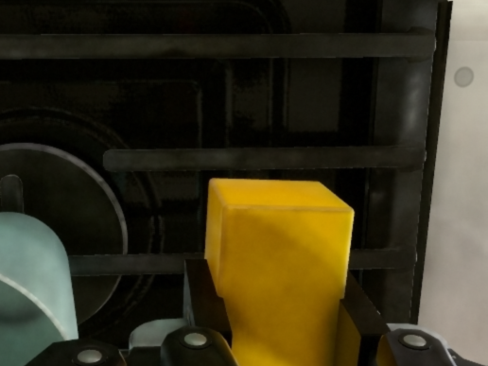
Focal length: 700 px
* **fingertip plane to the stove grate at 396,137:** 0.170 m
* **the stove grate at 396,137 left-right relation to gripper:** Right
